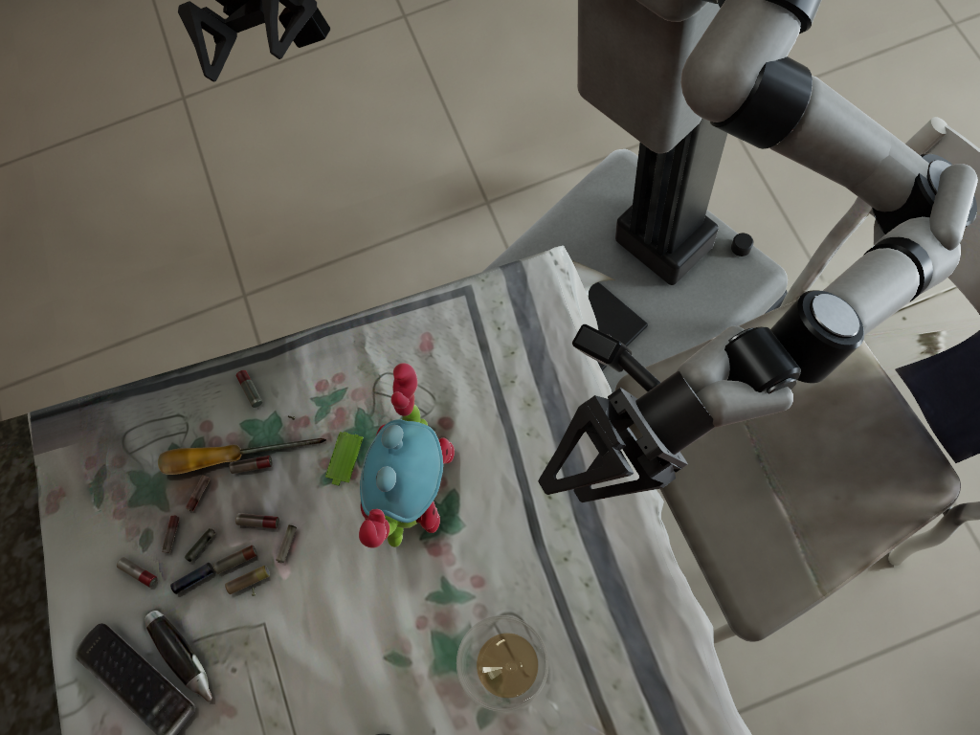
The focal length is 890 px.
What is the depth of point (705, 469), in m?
1.372
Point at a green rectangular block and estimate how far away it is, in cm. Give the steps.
Pixel: (339, 467)
Opposite edges: (335, 485), (351, 434)
Size in the image = sqrt((351 - 335)^2 + (485 - 434)^2) = 53 px
Physical size ≈ 6.3 cm
Depth = focal length * physical size / size in the image = 890 * 6.3 / 53 = 105.8 cm
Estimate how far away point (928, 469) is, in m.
1.344
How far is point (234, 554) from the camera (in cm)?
102.4
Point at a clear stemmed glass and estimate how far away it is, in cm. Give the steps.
Pixel: (501, 657)
Opposite edges: (502, 615), (502, 711)
Size in the image = 711 - 615 = 96 px
Physical size ≈ 8.7 cm
Depth = focal length * physical size / size in the image = 890 * 8.7 / 96 = 80.7 cm
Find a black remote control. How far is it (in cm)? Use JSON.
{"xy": [152, 687], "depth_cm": 97.3}
